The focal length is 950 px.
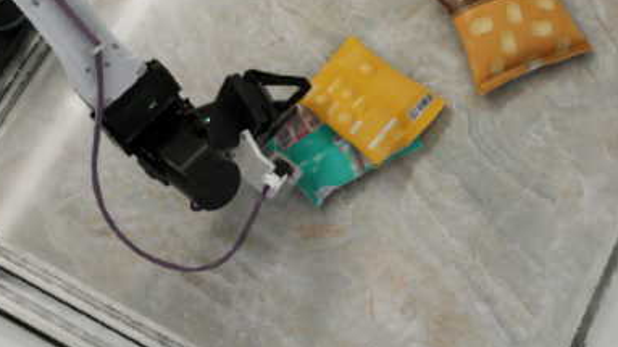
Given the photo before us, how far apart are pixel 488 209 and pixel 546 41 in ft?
0.72

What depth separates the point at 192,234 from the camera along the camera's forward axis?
43.35 inches

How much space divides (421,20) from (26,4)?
0.54 m

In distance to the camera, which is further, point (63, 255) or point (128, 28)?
point (128, 28)

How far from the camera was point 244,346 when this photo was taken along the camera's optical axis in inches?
41.89

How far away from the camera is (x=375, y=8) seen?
1.18 metres

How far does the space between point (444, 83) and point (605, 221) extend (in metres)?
0.25

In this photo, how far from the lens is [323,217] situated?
1.11 m

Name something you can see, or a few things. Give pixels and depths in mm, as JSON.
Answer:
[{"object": "orange snack bag", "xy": [496, 2], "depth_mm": 1140}]

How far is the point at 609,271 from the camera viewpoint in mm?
1131

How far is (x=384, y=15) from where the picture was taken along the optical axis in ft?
3.88

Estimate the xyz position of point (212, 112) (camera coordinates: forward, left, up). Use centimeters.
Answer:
(100.7, 10.3, 6.5)

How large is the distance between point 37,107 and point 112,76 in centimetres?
29.9

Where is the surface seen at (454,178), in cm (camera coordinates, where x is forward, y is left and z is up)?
(112.0, -17.2, -0.6)

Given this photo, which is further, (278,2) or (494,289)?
(278,2)

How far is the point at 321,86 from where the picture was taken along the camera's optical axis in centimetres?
110.6

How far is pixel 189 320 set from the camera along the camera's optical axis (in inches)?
42.22
